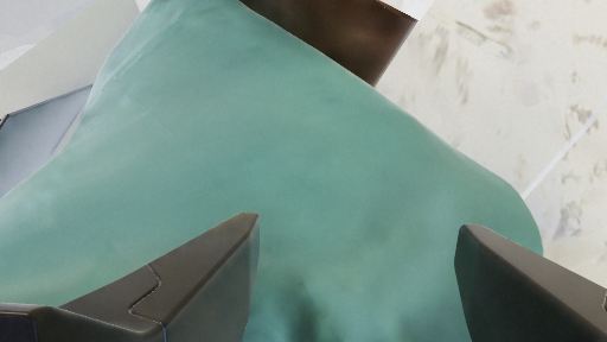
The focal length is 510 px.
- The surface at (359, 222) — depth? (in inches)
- Looks like 5.9 in.
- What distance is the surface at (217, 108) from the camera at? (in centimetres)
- Depth: 20.1 cm.
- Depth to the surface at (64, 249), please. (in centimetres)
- The surface at (64, 249) sits about 13.8 cm away.
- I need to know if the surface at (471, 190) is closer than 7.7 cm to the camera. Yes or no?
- no
